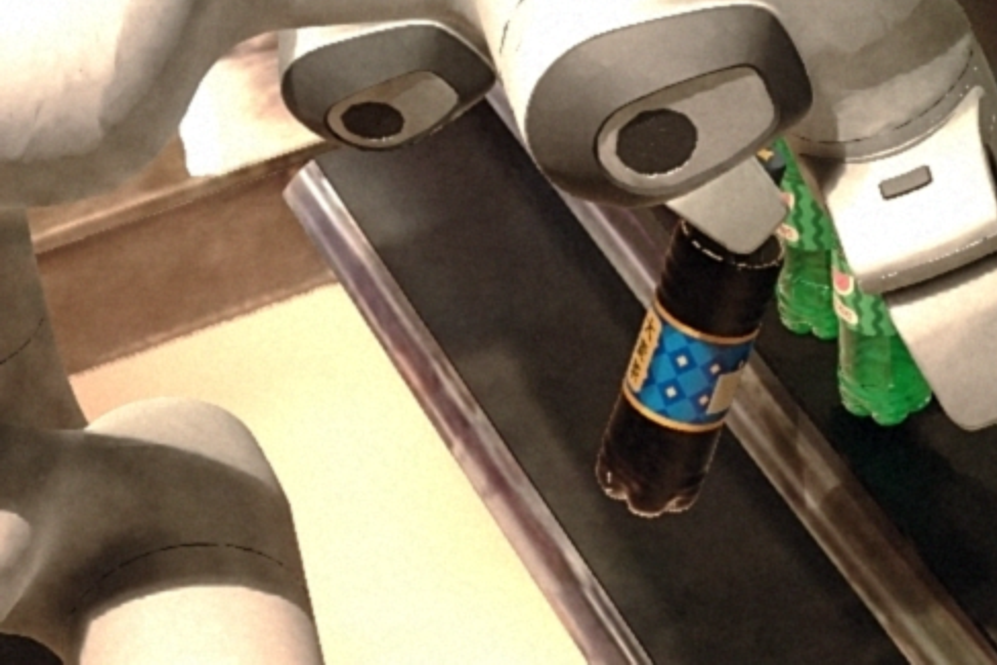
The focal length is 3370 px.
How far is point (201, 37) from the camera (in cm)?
128.5
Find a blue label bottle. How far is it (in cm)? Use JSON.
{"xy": [658, 402], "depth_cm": 188.5}
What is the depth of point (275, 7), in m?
1.35
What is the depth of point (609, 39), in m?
1.28
